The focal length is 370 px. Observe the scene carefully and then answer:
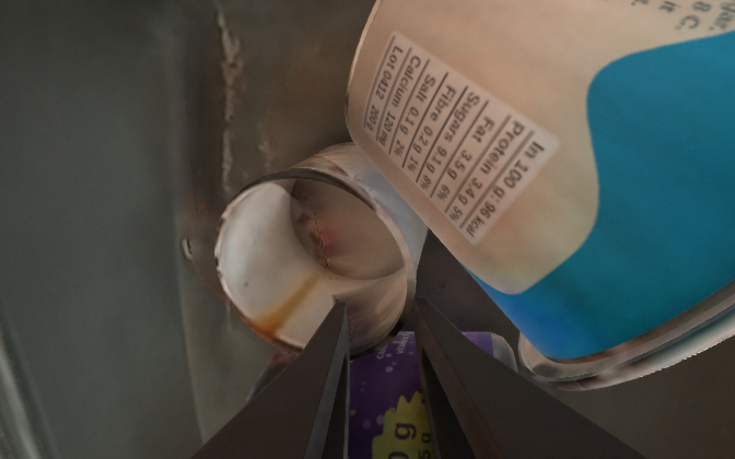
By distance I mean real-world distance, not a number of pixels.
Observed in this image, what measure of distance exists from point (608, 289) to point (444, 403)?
0.181ft

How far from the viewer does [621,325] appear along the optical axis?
0.191 ft

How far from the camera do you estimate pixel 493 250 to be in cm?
7.2

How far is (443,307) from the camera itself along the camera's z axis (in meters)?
0.167

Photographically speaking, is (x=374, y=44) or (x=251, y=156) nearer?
(x=374, y=44)

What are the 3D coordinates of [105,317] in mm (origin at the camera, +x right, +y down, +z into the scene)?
(-104, 35, 148)

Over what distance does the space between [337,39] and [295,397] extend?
0.123 m

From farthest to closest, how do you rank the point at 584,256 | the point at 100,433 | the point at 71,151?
the point at 100,433, the point at 71,151, the point at 584,256

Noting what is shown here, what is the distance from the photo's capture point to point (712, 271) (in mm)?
48

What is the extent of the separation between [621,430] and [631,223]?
0.547 ft

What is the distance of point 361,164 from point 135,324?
0.401ft

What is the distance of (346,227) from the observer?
0.161m

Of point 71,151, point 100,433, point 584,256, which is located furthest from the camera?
point 100,433

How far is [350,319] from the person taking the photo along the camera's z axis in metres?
0.140

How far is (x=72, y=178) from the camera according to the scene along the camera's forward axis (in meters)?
0.127

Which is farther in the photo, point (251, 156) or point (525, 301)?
point (251, 156)

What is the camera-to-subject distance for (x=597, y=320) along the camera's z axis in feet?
0.200

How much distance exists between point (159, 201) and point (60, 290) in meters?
0.046

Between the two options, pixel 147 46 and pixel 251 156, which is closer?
pixel 147 46

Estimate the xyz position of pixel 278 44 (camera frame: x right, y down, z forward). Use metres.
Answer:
(-0.034, -0.072, 0.142)

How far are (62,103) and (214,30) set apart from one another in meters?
0.059

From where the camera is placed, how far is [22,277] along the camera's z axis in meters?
0.121

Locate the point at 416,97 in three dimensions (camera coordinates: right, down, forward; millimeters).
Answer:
(9, -25, 70)
